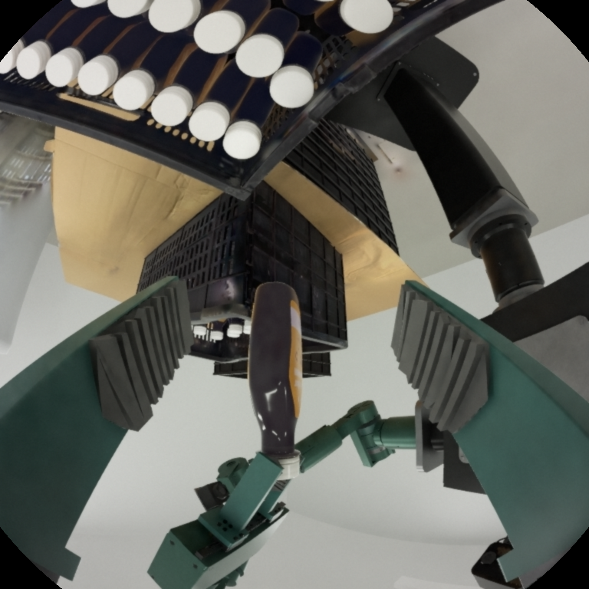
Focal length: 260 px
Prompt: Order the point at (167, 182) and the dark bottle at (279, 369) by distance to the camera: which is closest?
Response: The dark bottle at (279, 369).

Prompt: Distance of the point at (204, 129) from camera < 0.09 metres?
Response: No

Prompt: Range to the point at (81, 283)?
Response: Close to 0.841 metres.

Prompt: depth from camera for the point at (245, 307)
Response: Around 0.332 metres.

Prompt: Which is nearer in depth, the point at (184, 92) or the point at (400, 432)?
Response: The point at (184, 92) is nearer the lens.

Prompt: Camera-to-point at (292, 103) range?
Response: It's 0.180 metres away.

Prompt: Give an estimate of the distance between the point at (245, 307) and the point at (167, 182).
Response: Roughly 0.320 metres.

